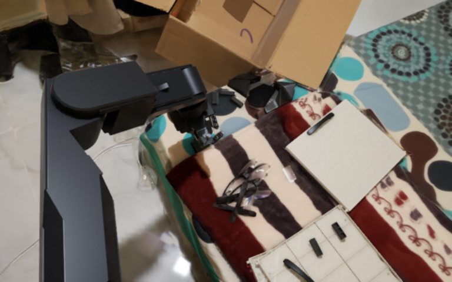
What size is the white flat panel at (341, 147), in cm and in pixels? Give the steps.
True span ≈ 24.0 cm
Edge pixels: (316, 122), (377, 183)
Span in pixels = √((377 − 316)² + (183 − 122)²) = 86 px
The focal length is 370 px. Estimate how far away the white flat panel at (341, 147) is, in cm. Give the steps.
Depth = focal length × true span ÷ span in pixels = 370 × 24.0 ÷ 86 = 103.3 cm
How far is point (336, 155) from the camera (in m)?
1.046
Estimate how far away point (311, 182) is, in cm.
100.8
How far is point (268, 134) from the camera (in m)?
1.060
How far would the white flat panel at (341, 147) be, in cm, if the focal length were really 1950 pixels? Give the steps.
Depth = focal length × true span ÷ span in pixels = 1950 × 24.0 ÷ 86 = 544.2 cm
